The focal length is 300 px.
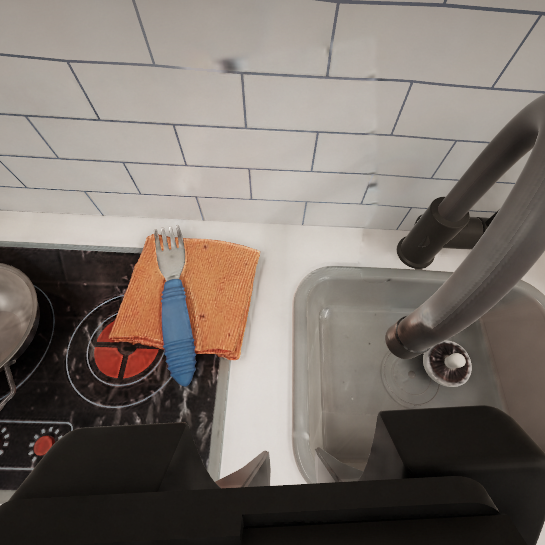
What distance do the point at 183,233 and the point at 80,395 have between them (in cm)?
15.8

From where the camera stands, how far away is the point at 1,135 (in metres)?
0.229

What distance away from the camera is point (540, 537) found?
19.9cm

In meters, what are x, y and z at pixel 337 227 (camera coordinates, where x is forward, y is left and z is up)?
(0.310, -0.068, 0.046)

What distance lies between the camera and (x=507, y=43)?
15.6 centimetres

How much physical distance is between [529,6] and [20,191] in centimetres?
38.2

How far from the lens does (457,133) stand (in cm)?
20.6

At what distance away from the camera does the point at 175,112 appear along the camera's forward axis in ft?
0.671

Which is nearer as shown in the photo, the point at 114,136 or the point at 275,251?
the point at 114,136

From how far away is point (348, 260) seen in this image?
0.293m

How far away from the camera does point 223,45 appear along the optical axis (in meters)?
0.167

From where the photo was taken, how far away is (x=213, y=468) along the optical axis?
0.212 m

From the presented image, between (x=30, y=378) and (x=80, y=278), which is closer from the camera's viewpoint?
(x=30, y=378)

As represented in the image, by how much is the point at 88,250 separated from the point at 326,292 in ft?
0.748

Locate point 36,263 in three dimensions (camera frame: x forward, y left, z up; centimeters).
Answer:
(28.1, 20.9, 0.8)

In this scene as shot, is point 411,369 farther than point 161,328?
Yes

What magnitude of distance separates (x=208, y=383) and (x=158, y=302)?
0.258 ft
